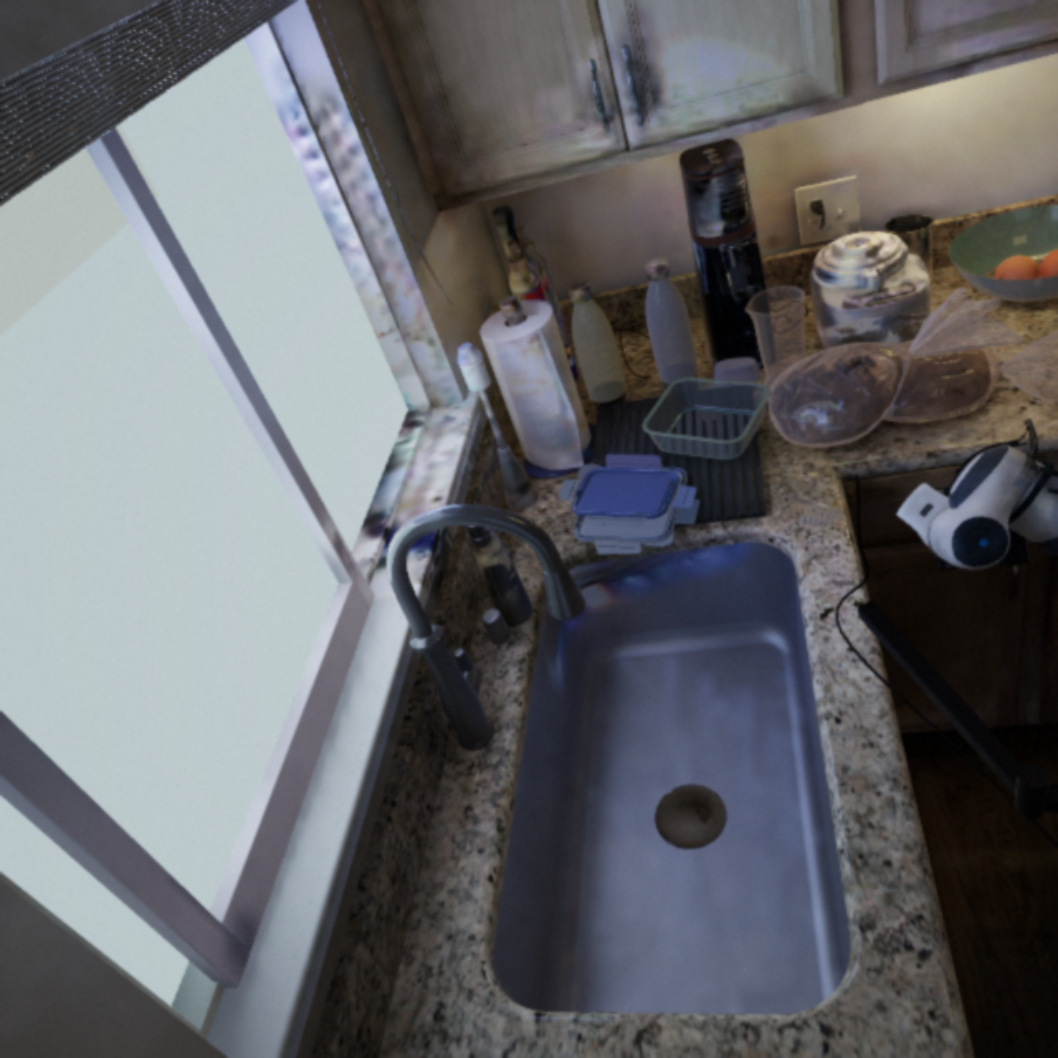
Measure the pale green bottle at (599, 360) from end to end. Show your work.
Real size ≈ 25.5 cm
Opposite edges: (577, 283), (611, 403)
Size in pixels = √((611 - 577)² + (403 - 283)²) = 125 px
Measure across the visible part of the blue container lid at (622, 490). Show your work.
Real size ≈ 25.0 cm
Opposite edges: (560, 490), (695, 490)
Size in pixels = 695 - 560 = 135 px
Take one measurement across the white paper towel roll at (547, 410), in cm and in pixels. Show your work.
Real size ≈ 35.2 cm
Opposite edges: (510, 296), (568, 474)
Size in pixels = √((568 - 510)² + (474 - 296)²) = 187 px
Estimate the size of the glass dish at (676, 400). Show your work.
Real size ≈ 20.5 cm
Opposite edges: (648, 413), (760, 422)
Size in pixels = √((760 - 648)² + (422 - 413)²) = 112 px
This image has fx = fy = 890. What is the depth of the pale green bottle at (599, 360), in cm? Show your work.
Distance from the camera = focal length × real size / size in pixels = 890 × 25.5 / 125 = 181.6 cm
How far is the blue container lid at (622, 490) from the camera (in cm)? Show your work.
Distance from the camera = focal length × real size / size in pixels = 890 × 25.0 / 135 = 164.8 cm
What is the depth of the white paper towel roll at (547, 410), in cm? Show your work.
Distance from the camera = focal length × real size / size in pixels = 890 × 35.2 / 187 = 167.5 cm
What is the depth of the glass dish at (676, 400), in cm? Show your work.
Distance from the camera = focal length × real size / size in pixels = 890 × 20.5 / 112 = 162.9 cm
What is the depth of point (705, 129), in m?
1.507
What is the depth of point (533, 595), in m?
1.512
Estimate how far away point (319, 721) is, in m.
1.110
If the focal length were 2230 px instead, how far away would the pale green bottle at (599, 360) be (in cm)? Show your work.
Distance from the camera = focal length × real size / size in pixels = 2230 × 25.5 / 125 = 454.9 cm
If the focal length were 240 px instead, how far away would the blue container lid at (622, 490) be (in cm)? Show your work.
Distance from the camera = focal length × real size / size in pixels = 240 × 25.0 / 135 = 44.4 cm
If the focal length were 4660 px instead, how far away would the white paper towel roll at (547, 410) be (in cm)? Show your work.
Distance from the camera = focal length × real size / size in pixels = 4660 × 35.2 / 187 = 877.2 cm
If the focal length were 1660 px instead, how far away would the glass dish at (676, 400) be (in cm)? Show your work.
Distance from the camera = focal length × real size / size in pixels = 1660 × 20.5 / 112 = 303.8 cm
